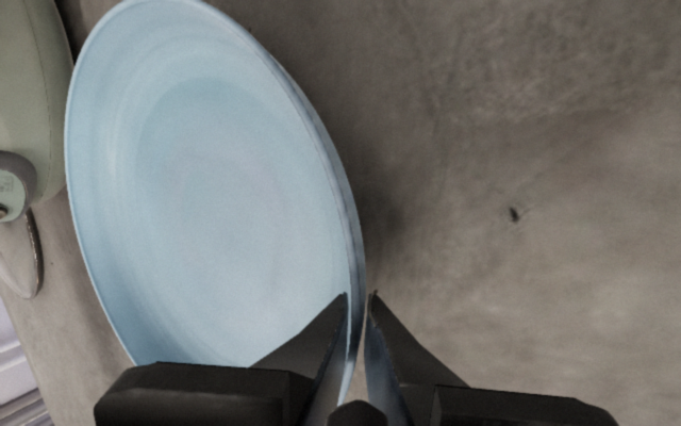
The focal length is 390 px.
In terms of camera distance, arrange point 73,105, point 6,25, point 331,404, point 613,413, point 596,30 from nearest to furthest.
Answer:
point 331,404 → point 596,30 → point 613,413 → point 73,105 → point 6,25

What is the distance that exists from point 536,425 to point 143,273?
23.4 centimetres

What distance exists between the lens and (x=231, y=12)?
213mm

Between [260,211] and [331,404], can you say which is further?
[260,211]

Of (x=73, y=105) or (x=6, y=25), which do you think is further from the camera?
(x=6, y=25)

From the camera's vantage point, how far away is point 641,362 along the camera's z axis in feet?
0.453

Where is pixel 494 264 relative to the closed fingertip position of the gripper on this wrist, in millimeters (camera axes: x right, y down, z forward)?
(58, -11, 26)

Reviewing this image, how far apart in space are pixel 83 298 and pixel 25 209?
165mm

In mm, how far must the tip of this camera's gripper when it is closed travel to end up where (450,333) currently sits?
69

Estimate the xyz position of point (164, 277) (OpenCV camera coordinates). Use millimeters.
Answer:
(-103, 38, 226)

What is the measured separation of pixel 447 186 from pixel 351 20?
8.5 cm

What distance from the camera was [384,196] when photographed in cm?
18.4

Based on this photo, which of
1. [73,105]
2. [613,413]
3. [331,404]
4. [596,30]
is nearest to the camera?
[331,404]

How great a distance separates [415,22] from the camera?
6.15 inches

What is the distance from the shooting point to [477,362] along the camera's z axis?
176mm

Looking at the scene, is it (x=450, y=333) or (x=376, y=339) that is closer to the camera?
(x=376, y=339)

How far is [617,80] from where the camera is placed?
0.124 meters

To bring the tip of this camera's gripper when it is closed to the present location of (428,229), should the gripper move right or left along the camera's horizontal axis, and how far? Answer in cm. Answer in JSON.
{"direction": "right", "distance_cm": 3.4}

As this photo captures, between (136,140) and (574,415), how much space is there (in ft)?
0.725

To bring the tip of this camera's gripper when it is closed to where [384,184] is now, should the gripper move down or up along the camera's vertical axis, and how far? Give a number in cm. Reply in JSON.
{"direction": "up", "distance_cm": 4.6}

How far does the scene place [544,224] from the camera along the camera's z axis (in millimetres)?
146

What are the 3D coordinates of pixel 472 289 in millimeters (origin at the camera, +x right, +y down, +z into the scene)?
(58, 33, 169)

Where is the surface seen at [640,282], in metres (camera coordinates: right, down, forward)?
(0.103, 0.024, 0.133)

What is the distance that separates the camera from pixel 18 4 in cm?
27.2

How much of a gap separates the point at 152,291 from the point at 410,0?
20.9 centimetres

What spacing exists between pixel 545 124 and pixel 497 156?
0.020 meters

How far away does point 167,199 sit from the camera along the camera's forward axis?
0.205m
